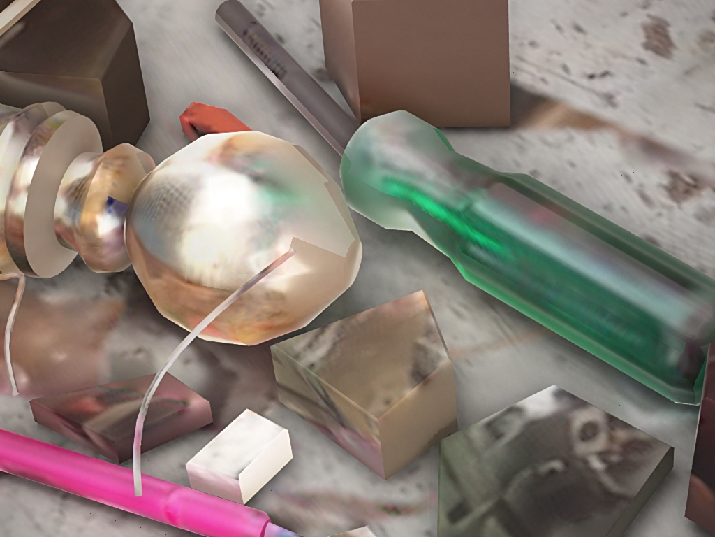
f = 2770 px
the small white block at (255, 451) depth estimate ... 56 cm
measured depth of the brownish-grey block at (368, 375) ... 55 cm
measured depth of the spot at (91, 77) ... 59 cm
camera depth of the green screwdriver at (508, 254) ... 57 cm
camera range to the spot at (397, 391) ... 55 cm
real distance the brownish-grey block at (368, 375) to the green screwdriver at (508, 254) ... 4 cm
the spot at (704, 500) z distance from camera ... 54 cm
